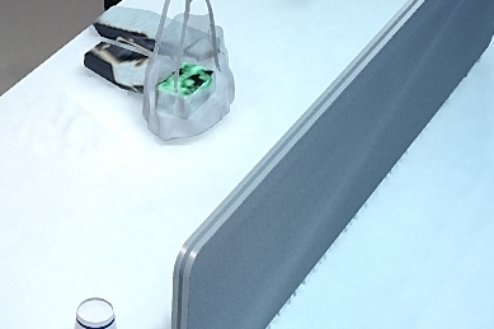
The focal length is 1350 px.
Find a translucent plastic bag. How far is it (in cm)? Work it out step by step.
Position in the image: (180, 38)
Edges: (148, 60), (228, 60)
Span in the image = 228 - 148 = 80 px
Actual span: about 14.0 cm
Distance from the camera = focal length * actual span / span in the image = 1350 * 14.0 / 80 = 236.2 cm
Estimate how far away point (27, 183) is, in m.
2.289
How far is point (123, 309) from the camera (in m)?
2.043
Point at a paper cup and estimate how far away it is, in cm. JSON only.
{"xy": [98, 319], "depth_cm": 190.4}
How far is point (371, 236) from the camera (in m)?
2.172
